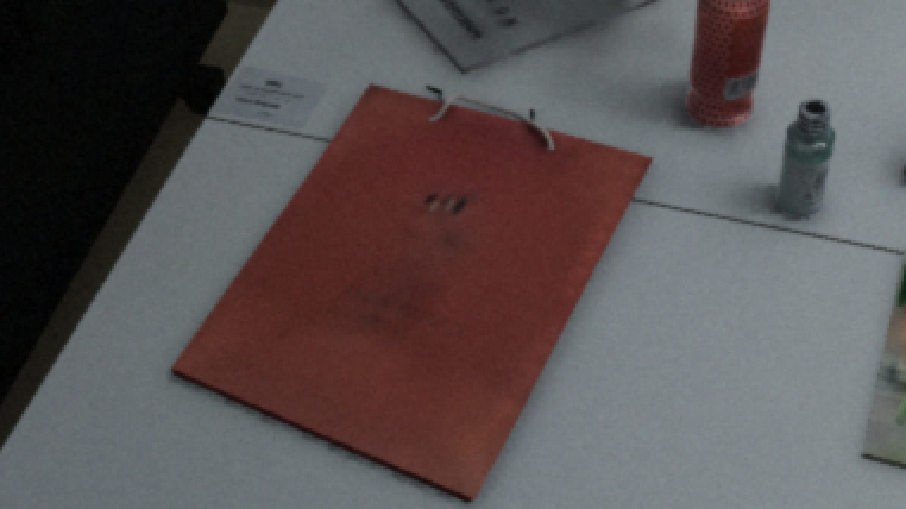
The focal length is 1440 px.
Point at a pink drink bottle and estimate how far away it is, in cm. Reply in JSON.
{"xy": [745, 1], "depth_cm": 128.4}
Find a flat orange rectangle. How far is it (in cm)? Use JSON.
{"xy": [398, 231], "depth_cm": 133.1}
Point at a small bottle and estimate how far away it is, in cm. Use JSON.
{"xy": [807, 196], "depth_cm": 127.5}
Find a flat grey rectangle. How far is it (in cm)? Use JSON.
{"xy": [474, 10], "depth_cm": 155.2}
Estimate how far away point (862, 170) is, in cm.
132.6
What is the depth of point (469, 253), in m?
1.301
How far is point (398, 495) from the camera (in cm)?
114.8
